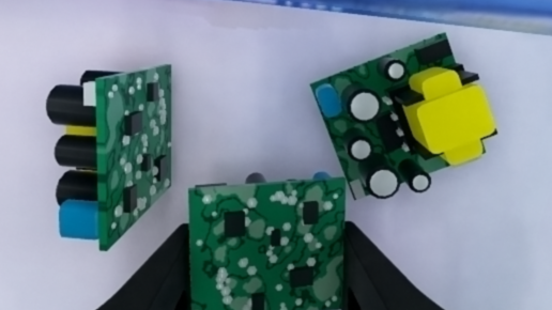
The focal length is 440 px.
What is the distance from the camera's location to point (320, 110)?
10.8 centimetres

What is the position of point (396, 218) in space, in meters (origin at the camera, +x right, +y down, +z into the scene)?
(0.032, 0.016, 0.119)

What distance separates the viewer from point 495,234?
11.9 cm

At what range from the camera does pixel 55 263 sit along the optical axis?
0.414 feet

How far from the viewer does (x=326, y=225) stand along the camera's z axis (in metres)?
0.103

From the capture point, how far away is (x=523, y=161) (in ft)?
0.372

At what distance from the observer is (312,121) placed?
11.2 centimetres

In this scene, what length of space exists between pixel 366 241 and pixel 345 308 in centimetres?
1.9

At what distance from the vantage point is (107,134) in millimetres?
79

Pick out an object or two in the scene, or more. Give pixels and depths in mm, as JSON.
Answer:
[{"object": "green circuit board", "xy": [267, 266], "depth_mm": 103}]

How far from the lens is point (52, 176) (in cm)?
11.9

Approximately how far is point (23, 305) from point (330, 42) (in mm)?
111

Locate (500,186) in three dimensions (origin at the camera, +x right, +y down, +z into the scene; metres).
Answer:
(0.058, 0.007, 0.116)
